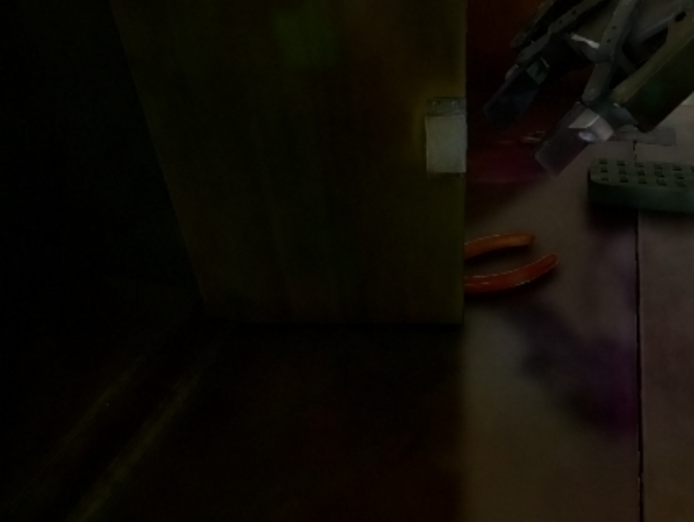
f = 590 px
The surface at [176, 138] appears at a camera distance of 28.9 cm.
The surface at [515, 253] appears at a camera distance of 38.5 cm.
The surface at [284, 273] appears at a camera distance of 32.7 cm.
The surface at [192, 160] appears at a camera distance of 29.4 cm.
The surface at [248, 260] appears at a camera distance of 32.6 cm.
The surface at [7, 145] appears at a camera distance of 36.4 cm.
The camera sees the surface at [470, 357] at a depth of 31.2 cm.
